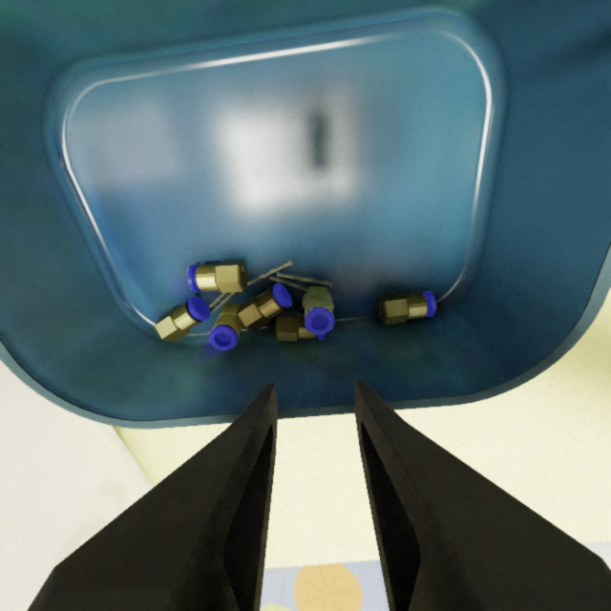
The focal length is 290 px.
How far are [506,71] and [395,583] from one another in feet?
0.612

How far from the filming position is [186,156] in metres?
0.141

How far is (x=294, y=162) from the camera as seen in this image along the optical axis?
5.59 inches

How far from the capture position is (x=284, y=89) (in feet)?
0.421

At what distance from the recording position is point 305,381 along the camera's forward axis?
0.149 metres

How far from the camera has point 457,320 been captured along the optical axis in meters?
0.163

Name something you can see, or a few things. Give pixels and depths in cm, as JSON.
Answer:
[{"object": "pipe connector", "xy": [313, 300], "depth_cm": 15.3}]

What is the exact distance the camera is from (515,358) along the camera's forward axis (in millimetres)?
130

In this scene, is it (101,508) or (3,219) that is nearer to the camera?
(3,219)

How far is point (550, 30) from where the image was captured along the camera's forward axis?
98 millimetres

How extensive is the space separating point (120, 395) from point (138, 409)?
0.013 meters

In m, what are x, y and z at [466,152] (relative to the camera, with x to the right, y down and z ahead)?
(0.079, -0.075, 0.140)

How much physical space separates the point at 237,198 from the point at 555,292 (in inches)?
6.00

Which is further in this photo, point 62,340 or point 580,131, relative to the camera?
point 62,340

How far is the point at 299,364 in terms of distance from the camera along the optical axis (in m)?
0.160

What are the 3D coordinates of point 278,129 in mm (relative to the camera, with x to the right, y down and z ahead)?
(-13, -83, 135)

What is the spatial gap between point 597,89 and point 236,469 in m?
0.156

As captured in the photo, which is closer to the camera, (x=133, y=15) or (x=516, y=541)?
(x=516, y=541)
